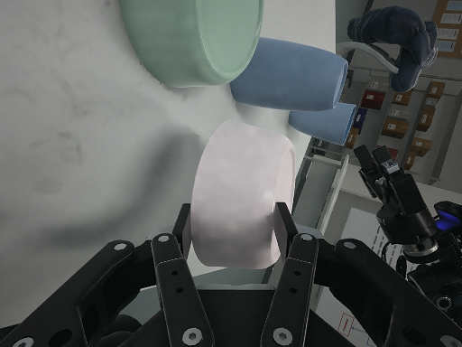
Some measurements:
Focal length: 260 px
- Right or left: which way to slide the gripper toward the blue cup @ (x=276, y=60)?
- Right
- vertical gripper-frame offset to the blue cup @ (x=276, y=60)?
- Up 99 mm
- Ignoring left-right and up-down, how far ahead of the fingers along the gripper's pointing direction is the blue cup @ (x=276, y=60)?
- About 129 mm
